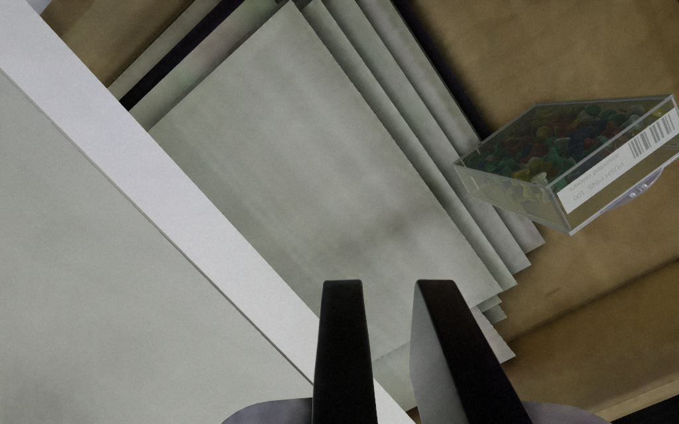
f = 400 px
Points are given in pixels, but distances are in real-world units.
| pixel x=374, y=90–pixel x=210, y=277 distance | 15.3 cm |
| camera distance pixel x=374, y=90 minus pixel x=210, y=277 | 9.9 cm |
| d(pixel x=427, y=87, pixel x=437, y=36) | 3.2 cm |
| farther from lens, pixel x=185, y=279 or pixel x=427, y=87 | Pixel x=427, y=87 |
